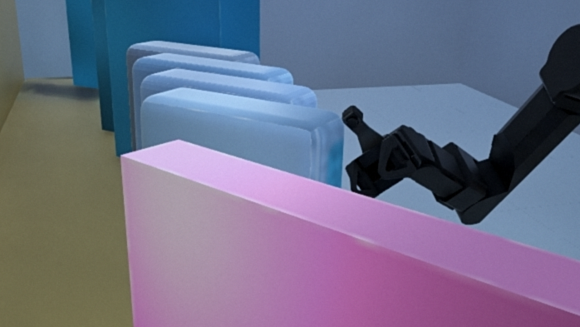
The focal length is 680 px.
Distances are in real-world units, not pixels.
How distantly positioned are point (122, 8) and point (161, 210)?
50.4 centimetres

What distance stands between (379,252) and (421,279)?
13 millimetres

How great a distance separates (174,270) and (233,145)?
17.7cm

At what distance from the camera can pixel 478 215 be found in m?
1.37

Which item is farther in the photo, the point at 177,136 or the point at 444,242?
the point at 177,136

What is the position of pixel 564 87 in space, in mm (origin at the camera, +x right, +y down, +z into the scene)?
(461, -127, 1117)

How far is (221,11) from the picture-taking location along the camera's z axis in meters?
0.61

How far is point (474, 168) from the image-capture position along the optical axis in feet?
4.31

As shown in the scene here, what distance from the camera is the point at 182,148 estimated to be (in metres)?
0.24

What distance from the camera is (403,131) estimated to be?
1.11m

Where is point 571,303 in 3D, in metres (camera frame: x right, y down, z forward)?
(0.059, 0.029, 0.139)

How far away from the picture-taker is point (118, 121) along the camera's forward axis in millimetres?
730

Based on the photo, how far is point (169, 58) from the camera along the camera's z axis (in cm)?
55.0

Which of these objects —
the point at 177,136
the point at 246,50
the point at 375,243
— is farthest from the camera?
the point at 246,50

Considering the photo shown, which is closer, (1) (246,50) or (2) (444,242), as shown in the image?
(2) (444,242)

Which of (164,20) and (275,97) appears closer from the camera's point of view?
(275,97)

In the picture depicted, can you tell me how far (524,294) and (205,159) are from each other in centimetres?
11.9

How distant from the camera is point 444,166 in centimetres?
120.2

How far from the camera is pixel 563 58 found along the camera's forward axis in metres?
1.13

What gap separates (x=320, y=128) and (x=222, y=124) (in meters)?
0.06

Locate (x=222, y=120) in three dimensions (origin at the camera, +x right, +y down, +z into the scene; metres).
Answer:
(-0.039, -0.025, 0.398)

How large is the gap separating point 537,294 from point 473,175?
1155 millimetres

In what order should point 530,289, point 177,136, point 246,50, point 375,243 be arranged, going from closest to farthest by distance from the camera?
1. point 530,289
2. point 375,243
3. point 177,136
4. point 246,50
